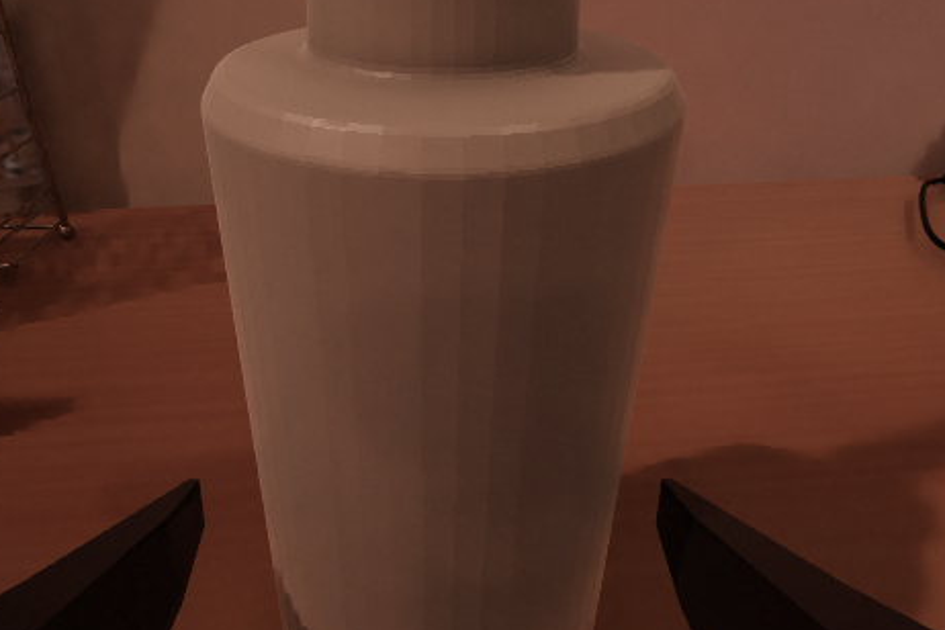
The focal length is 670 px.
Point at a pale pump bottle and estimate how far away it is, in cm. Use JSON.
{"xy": [500, 313], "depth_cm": 7.6}
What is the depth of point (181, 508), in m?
0.12
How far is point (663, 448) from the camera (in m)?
0.23
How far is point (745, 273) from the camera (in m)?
0.33
